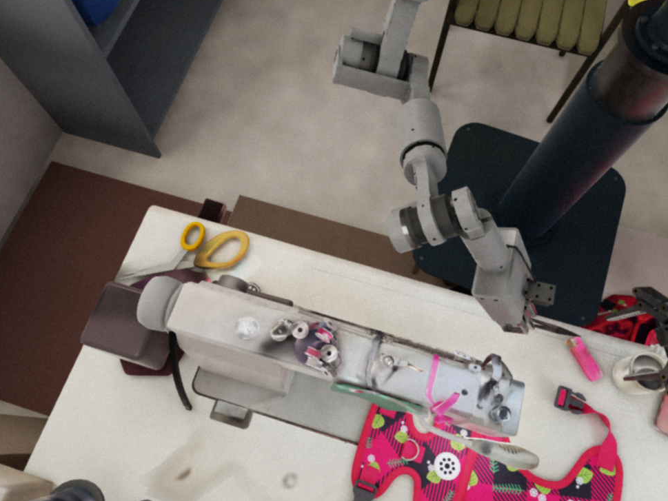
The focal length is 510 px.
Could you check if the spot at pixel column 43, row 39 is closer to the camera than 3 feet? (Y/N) N
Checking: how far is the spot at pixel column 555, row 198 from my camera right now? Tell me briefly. Maybe 3.9 feet.
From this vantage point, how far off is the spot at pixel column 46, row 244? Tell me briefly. Depth: 5.6 feet.
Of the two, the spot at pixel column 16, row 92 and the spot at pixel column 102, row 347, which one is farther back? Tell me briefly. Probably the spot at pixel column 16, row 92.
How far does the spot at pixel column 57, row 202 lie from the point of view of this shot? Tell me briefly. It's roughly 5.8 feet from the lens.
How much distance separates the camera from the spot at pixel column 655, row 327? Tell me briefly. 4.8 feet from the camera.
